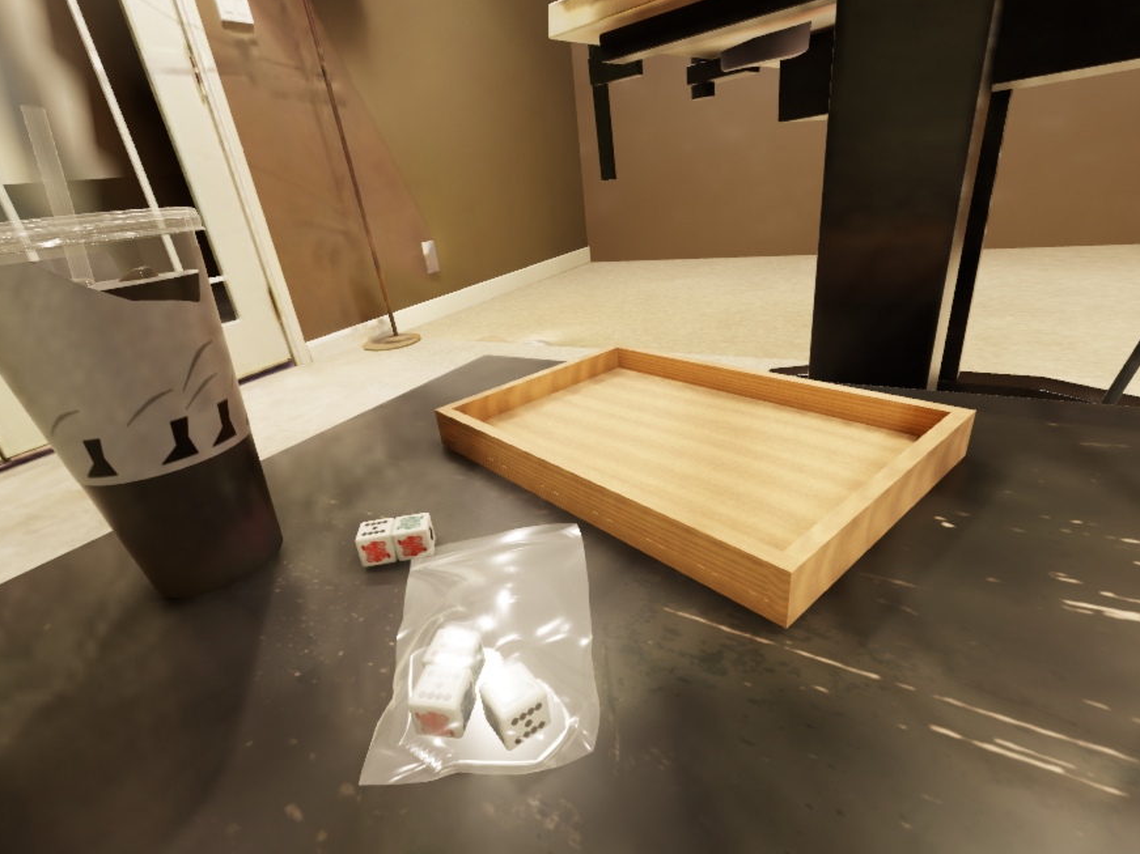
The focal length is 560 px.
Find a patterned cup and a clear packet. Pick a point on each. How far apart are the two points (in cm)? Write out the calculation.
Patterned cup: at (100, 340), depth ≈ 19.8 cm
Clear packet: at (474, 650), depth ≈ 18.4 cm
Offset across the image ≈ 17.1 cm
Depth offset = 19.8 - 18.4 = 1.4 cm
Distance = sqrt(offset across the image^2 + depth offset^2) = sqrt(17.1^2 + 1.4^2) = 17.2 cm
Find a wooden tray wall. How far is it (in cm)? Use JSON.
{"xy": [473, 407], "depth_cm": 37.6}
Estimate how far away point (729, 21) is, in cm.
47.3
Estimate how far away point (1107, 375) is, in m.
1.290
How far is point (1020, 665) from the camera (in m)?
0.175
